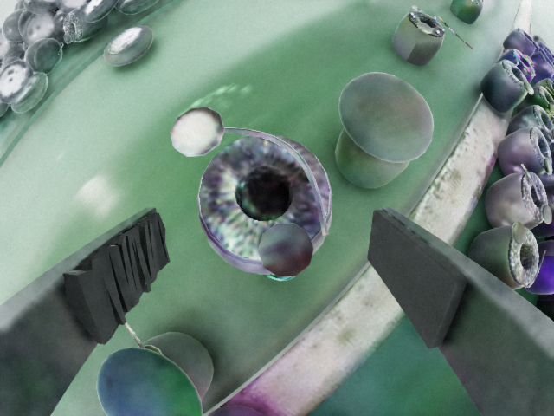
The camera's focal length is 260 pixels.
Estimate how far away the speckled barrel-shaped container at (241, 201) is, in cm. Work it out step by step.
Real span ≈ 4.3 cm
Edge pixels: (220, 257), (268, 134)
Span in the image = √((268 − 220)² + (257 − 134)²) = 132 px
Depth = focal length × real span ÷ span in the image = 260 × 4.3 ÷ 132 = 8.5 cm
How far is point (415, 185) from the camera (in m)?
0.185
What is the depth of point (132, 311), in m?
0.158
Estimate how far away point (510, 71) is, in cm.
15.9
